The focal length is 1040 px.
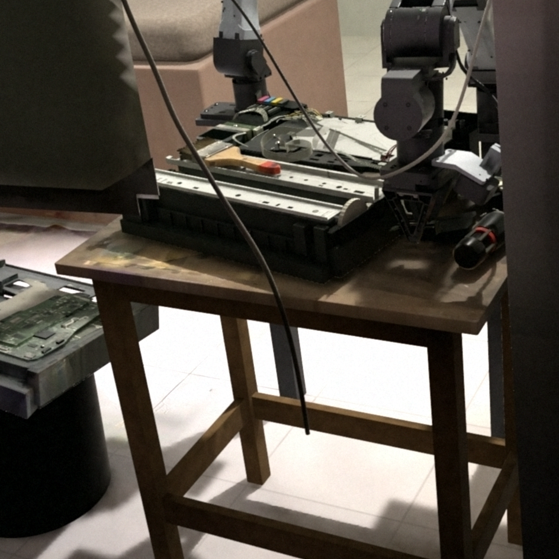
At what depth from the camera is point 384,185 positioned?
4.141ft

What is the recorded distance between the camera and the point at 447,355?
1262mm

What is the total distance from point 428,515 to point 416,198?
0.78m

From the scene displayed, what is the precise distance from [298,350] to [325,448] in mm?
220

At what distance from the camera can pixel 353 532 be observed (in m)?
1.83

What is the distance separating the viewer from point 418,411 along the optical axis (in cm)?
212.8

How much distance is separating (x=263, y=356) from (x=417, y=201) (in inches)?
46.42

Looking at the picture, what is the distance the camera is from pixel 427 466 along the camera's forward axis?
6.446ft

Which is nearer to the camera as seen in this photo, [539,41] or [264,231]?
[539,41]

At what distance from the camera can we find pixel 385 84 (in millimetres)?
1146

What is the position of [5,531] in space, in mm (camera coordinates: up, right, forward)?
(-465, -506, 1923)

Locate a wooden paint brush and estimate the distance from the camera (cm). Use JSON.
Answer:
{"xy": [227, 151], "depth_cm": 154.4}

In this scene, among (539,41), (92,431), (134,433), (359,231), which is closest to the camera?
(539,41)

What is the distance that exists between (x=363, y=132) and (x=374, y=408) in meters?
0.76

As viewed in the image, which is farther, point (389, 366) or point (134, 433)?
point (389, 366)

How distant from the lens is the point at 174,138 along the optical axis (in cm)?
288.8

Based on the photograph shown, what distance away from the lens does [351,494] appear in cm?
192.2

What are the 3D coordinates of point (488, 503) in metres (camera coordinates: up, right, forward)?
(-0.334, 0.313, 1.561)
